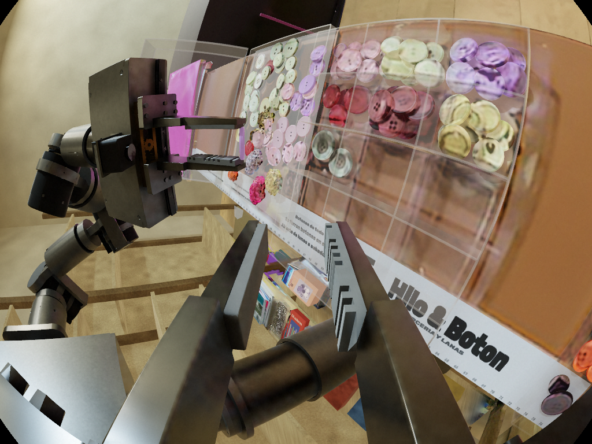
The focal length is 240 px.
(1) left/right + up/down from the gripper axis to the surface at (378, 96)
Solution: 6.3 centimetres to the right / 6.5 centimetres up
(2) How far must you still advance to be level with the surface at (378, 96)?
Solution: 12.1 centimetres
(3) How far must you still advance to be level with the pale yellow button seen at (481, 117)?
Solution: 5.6 centimetres
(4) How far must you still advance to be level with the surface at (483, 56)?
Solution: 6.1 centimetres
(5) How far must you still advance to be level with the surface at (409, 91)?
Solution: 10.2 centimetres
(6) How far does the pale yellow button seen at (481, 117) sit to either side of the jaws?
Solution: 11.5 centimetres to the right
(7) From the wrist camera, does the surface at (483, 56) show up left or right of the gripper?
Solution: Right
